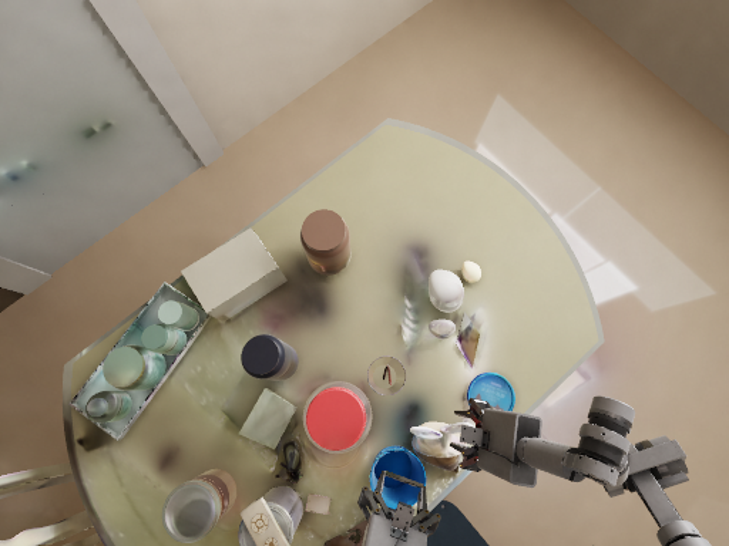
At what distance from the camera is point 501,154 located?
2093 mm

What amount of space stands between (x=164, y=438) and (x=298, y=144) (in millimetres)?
1487

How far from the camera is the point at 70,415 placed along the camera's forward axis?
1035 millimetres

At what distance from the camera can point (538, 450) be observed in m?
0.570

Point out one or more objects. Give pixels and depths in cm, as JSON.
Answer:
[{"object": "small pale green jar", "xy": [98, 404], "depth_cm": 95.1}, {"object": "large clear jar", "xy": [326, 425], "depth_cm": 84.5}, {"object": "small green container", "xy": [188, 320], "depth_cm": 102.6}]

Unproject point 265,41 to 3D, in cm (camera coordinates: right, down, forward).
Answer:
(-39.9, -93.4, 174.5)

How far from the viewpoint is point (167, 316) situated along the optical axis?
0.985 meters

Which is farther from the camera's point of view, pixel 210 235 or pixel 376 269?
pixel 210 235

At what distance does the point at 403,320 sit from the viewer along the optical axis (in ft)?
3.611

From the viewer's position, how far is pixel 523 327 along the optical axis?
1.099 m

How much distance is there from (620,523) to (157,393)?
69.44 inches

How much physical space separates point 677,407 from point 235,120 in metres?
2.278

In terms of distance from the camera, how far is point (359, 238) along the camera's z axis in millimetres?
1157

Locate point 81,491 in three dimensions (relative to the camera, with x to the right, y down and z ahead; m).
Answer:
(-0.649, 0.502, 0.993)

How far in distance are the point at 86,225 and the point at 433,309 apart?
1.568 m

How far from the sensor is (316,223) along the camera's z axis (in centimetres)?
96.4

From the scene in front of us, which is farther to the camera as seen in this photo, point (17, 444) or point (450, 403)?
point (17, 444)

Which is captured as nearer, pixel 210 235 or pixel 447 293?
pixel 447 293
